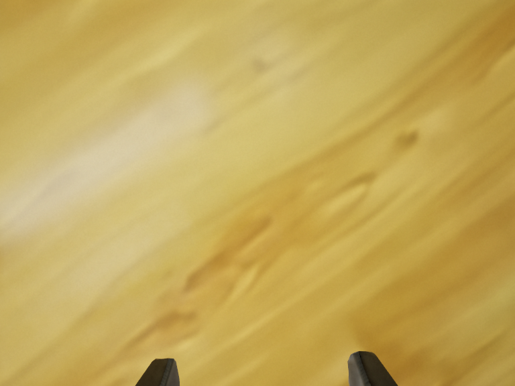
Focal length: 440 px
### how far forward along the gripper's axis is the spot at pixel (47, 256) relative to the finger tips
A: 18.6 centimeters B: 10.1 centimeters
B: 10.1 centimeters

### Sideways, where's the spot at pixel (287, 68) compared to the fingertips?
Right 1.5 centimeters

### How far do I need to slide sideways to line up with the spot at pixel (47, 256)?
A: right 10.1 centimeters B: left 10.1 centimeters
B: left 10.1 centimeters

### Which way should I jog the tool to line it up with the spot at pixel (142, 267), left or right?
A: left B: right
A: left

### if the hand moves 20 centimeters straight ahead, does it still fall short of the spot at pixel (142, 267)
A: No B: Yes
A: No

